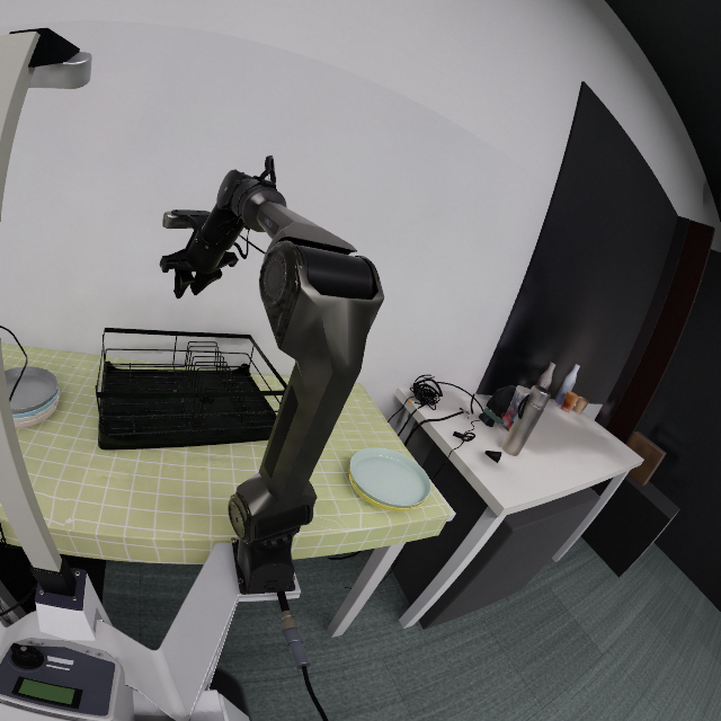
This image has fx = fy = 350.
1. Checking: how far is the pale green plate near column 381, row 475 from my camera right now?
0.738 m
2. What's the camera depth reading for point column 70, row 505?
0.397 m
3. How far into the scene is point column 448, row 9, counting from the camera?
0.674 m
4. how far away is the black dish rack near column 114, row 395 from the camera in this shot
0.510 m
